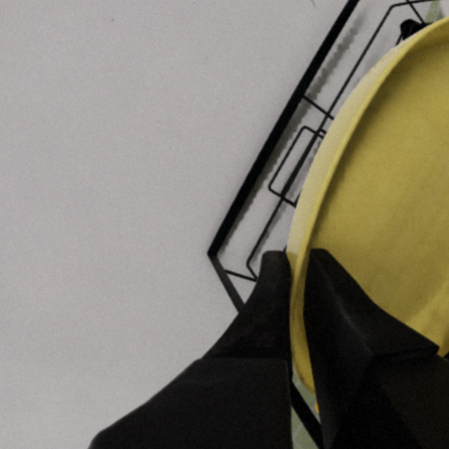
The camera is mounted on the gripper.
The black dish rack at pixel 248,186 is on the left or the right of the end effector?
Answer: That's left.
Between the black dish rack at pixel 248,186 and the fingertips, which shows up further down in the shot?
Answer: In the shot, the fingertips appear further down.
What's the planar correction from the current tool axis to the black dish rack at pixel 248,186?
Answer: Shift 2.6 centimetres left and 5.3 centimetres down.
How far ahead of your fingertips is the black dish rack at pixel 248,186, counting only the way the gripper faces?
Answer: Approx. 23.6 centimetres.
